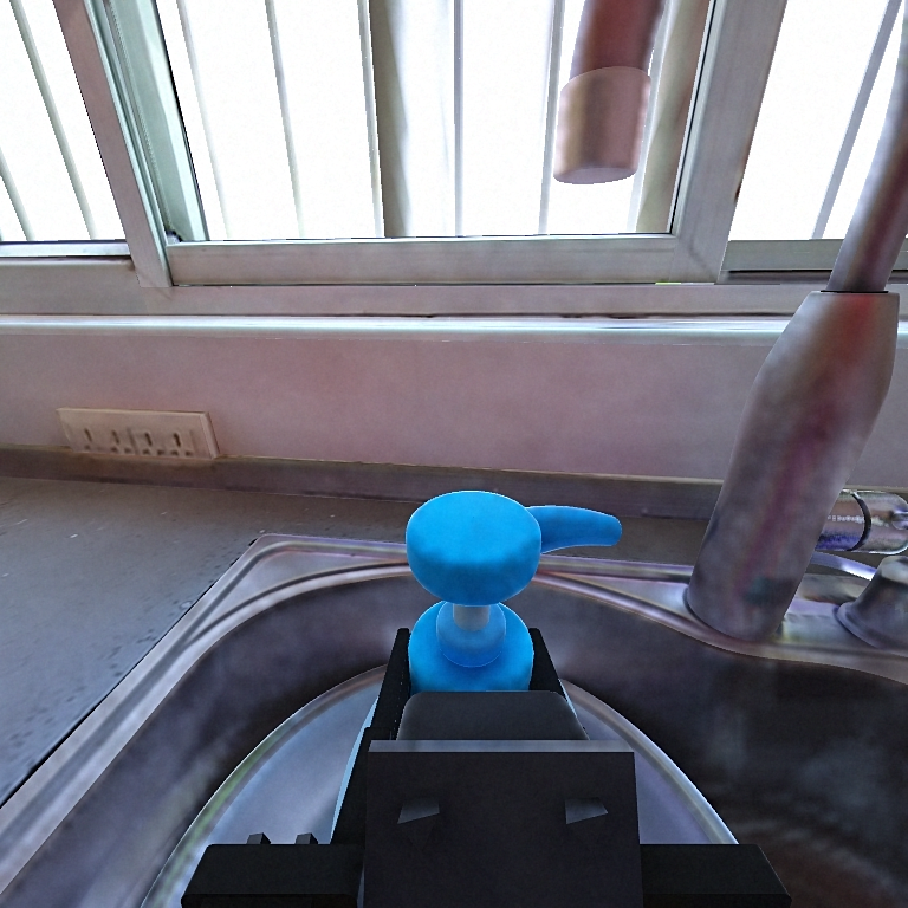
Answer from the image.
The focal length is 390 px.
1. how much the gripper must go left-right, up-down and front-back for touching the metal tap at (792, 491)? Reply in plain English.
186 mm to the right, 17 mm up and 100 mm forward in the gripper frame.
2. Find the gripper displacement, left-right and up-down in the camera view, that aligns it with the tap spout at (620, 50). Answer in a sentence.
Correction is 39 mm to the right and 171 mm up.
3. Could you work out the full three-part move from my fingertips to the shiny metal cylinder? Reply in plain English.
To get to the shiny metal cylinder: 250 mm to the right, 3 mm up and 112 mm forward.
4. What is the forward (approach-axis) distance from the jaw tips to the tap spout at (620, 50)? Tell me briefly.
Still 21 mm.
